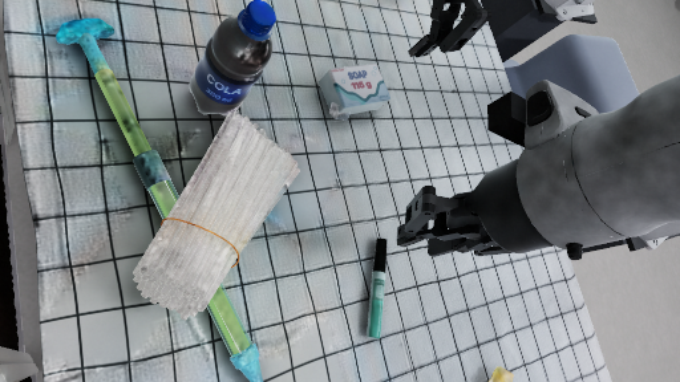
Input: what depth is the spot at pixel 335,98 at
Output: 58.6 centimetres.
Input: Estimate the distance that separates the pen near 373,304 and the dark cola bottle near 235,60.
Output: 30.4 centimetres.
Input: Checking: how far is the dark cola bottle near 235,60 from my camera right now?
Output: 41.4 centimetres.
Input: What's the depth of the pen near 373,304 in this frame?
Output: 53.3 centimetres.
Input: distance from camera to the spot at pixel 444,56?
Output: 75.9 centimetres.
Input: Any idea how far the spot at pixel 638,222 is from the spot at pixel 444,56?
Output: 52.5 centimetres.
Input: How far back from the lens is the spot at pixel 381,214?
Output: 59.7 centimetres.
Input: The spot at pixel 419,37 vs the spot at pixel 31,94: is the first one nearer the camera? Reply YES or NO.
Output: NO.
